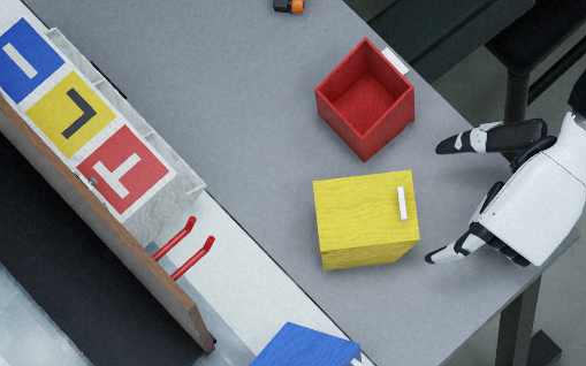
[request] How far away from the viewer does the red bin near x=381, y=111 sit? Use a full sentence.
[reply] The range from the camera to the red bin near x=381, y=111 is 2.19 m.
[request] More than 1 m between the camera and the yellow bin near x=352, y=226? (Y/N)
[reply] Y.
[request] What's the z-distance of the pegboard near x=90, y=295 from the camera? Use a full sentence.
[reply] The photo places the pegboard near x=90, y=295 at a depth of 2.14 m.
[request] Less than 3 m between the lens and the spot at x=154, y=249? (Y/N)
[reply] Y.
